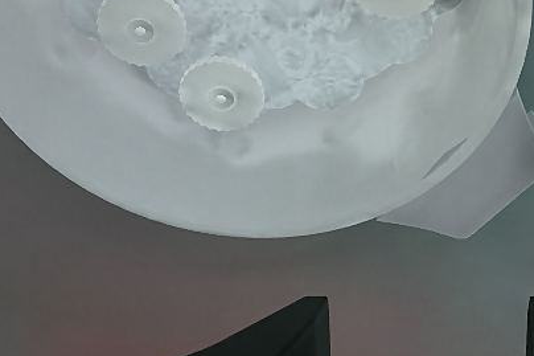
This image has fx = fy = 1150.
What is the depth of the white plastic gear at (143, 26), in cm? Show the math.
Actual size ≈ 1.6 cm
Edges: (97, 13), (184, 38)
Size in pixels = √((184 − 97)² + (38 − 13)²) = 91 px
Distance from the camera = focal length × actual size ÷ size in pixels = 1150 × 1.6 ÷ 91 = 20.2 cm
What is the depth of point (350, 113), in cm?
22.6
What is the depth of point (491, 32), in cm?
19.8
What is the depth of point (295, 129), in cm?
22.7
